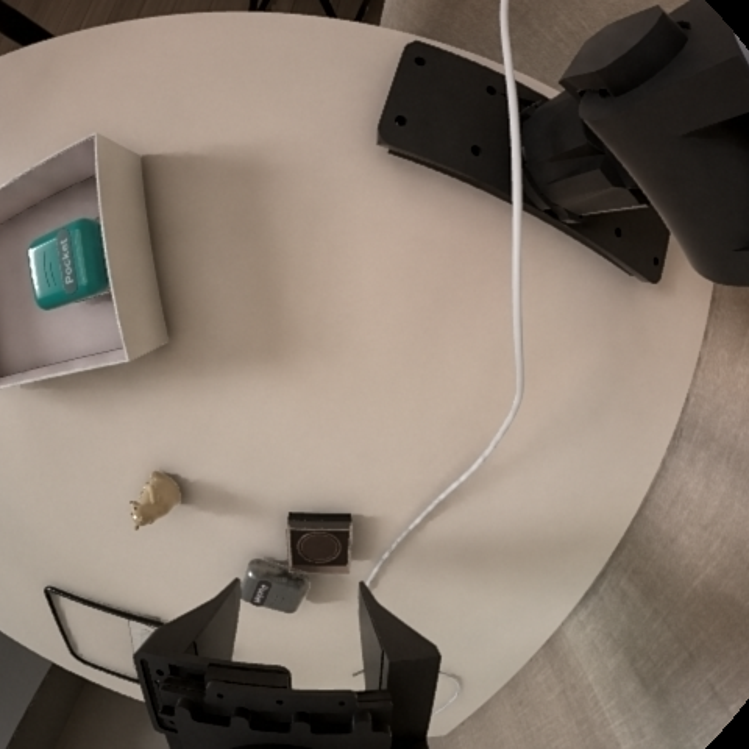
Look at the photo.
[INFO] jaw alignment to the beige bear figurine at 155,501: left by 8.8 cm, then up by 4.5 cm
[INFO] L/R of the grey case at 281,587 w.r.t. gripper: left
[INFO] pre-approach TCP alignment for the black case at 323,554: right by 1.4 cm, then up by 0.8 cm
[INFO] EE-frame delta to the spot at 617,646: right by 29.0 cm, then down by 13.4 cm, then forward by 3.5 cm
[INFO] fingers-to-spot at 554,706 vertical offset, gripper frame: down by 24.6 cm
[INFO] fingertip plane to the beige bear figurine at 155,501: 1.1 cm
[INFO] the spot at 617,570 alignment move from the gripper's centerline: right by 30.5 cm, then down by 6.7 cm
